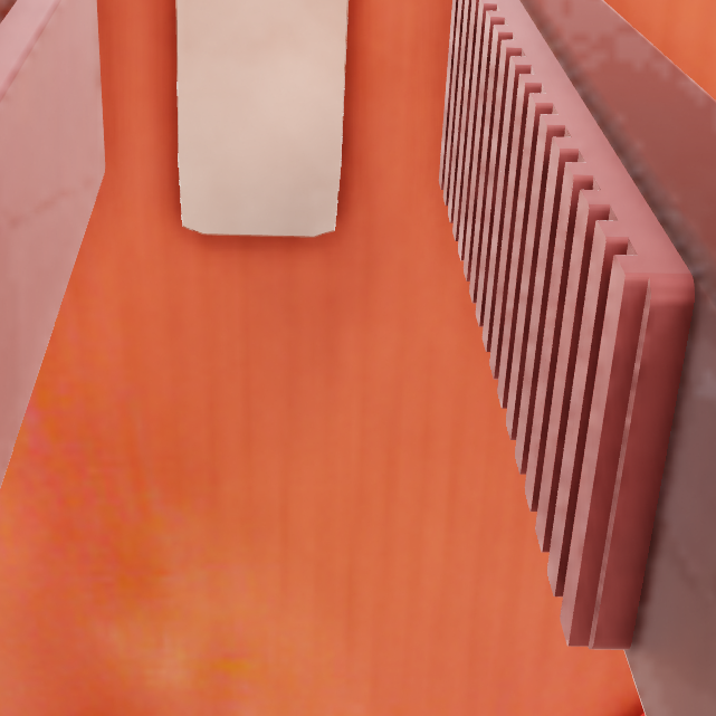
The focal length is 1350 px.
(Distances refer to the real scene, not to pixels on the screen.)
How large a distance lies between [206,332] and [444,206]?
0.032m

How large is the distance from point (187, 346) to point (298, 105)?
34 millimetres

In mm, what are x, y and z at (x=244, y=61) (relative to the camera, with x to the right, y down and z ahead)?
(-12, -31, 144)

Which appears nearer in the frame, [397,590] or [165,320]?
[165,320]

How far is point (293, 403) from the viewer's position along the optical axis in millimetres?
167

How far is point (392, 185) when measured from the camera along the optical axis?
15.4 centimetres

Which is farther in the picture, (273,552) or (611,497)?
(273,552)

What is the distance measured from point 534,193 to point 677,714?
0.033 metres

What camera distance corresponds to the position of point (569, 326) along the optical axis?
71 millimetres

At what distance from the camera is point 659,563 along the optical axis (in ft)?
0.211

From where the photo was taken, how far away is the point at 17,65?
8.5 centimetres

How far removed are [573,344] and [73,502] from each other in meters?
0.114

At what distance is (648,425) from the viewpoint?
0.063 meters

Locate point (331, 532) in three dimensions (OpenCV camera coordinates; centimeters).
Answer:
(-0.4, 2.3, 17.6)

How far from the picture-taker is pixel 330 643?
0.607ft

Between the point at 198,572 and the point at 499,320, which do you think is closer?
the point at 499,320

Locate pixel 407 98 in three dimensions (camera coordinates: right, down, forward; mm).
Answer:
(5, -28, 149)

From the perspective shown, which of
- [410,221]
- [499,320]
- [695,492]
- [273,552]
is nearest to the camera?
[695,492]

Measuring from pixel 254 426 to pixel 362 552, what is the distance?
0.079 ft

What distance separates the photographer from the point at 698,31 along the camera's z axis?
0.483ft

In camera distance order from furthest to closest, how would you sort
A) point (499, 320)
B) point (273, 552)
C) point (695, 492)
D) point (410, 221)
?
1. point (273, 552)
2. point (410, 221)
3. point (499, 320)
4. point (695, 492)

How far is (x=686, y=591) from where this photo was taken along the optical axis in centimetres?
6.0
